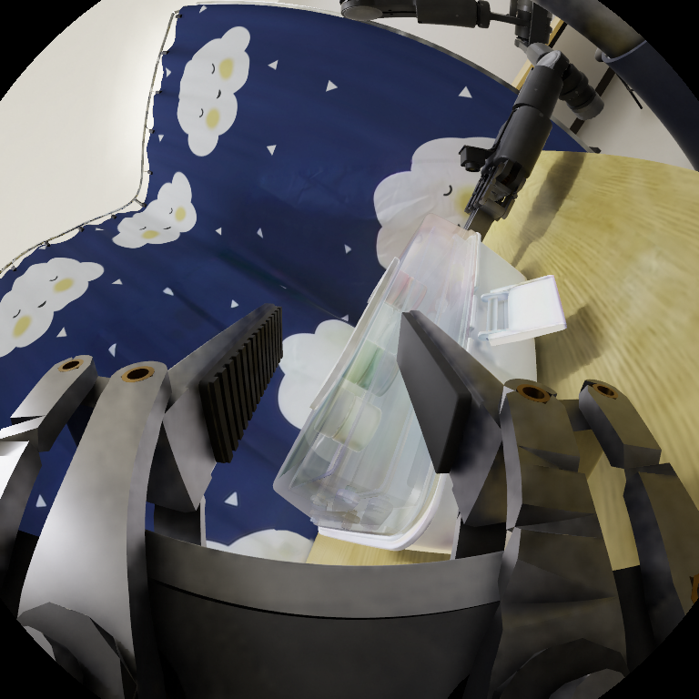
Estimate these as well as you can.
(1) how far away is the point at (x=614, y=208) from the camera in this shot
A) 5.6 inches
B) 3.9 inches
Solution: A) 5.6 inches
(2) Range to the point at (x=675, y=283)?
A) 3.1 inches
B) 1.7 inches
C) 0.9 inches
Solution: A) 3.1 inches
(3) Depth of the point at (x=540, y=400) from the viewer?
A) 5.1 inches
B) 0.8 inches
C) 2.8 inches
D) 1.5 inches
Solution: D) 1.5 inches
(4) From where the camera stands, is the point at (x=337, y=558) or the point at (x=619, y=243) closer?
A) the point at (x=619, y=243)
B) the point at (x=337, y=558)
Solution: A) the point at (x=619, y=243)
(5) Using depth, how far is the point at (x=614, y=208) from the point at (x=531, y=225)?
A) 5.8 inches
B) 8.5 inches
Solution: A) 5.8 inches
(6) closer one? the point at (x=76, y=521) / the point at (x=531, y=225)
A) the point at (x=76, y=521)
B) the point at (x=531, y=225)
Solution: A) the point at (x=76, y=521)
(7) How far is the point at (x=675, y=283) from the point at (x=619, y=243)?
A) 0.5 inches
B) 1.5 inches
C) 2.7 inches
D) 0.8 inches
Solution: C) 2.7 inches
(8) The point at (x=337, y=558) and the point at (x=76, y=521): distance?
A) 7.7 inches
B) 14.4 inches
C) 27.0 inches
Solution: B) 14.4 inches
